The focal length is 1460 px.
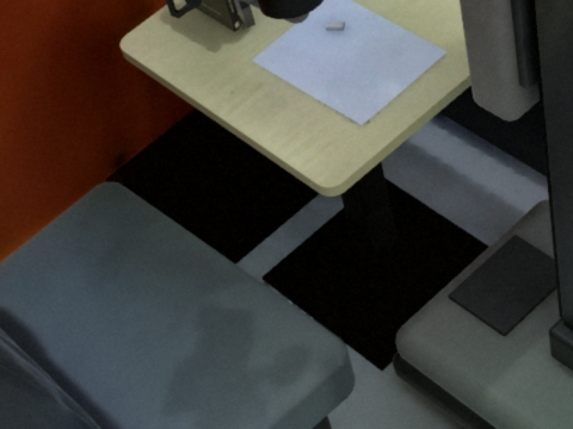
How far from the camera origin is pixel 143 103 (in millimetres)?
2881

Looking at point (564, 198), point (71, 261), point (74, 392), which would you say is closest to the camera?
point (564, 198)

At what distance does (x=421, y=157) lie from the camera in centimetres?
339.0

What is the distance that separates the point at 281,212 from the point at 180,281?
670 mm

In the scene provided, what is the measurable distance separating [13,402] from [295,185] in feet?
3.804

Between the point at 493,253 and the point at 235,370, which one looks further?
the point at 493,253

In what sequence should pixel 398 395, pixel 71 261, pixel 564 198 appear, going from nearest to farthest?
pixel 564 198, pixel 71 261, pixel 398 395

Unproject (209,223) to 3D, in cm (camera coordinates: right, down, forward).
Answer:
(-16.7, 1.9, 315.1)

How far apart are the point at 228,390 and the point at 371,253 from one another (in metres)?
0.684

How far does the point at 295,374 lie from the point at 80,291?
1.545ft

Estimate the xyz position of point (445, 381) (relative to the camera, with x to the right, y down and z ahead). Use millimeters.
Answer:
(304, 320, 2787)

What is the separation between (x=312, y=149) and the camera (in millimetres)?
2460

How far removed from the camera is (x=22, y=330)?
105.34 inches

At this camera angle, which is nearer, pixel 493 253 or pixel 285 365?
pixel 285 365

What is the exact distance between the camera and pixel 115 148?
2.890 meters

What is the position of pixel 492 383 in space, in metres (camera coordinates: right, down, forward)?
(0.385, 0.316, 2.733)

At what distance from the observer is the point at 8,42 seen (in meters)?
2.569

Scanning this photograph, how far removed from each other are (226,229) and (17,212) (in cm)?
56.3

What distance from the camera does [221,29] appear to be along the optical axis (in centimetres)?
269.9

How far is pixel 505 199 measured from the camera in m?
3.263

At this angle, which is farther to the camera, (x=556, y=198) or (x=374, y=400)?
(x=374, y=400)

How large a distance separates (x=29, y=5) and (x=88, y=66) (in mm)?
210

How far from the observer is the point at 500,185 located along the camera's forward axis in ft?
10.800
